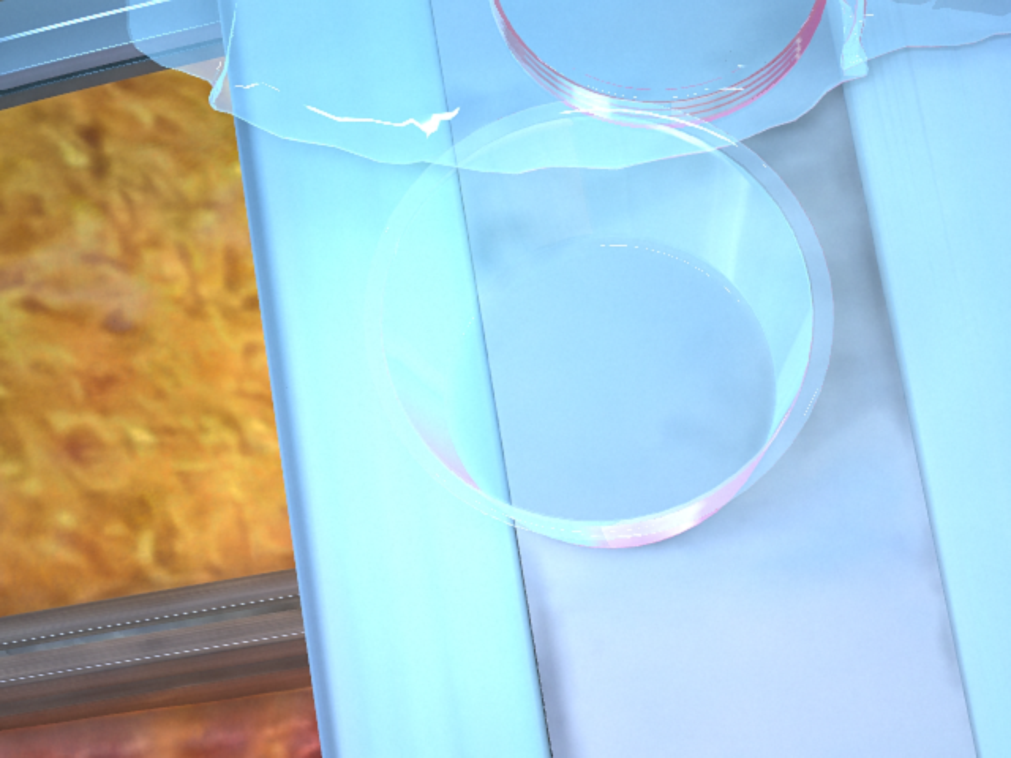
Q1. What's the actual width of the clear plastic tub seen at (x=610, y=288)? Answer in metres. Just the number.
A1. 0.14

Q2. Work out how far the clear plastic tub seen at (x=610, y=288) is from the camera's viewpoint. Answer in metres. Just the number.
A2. 1.21

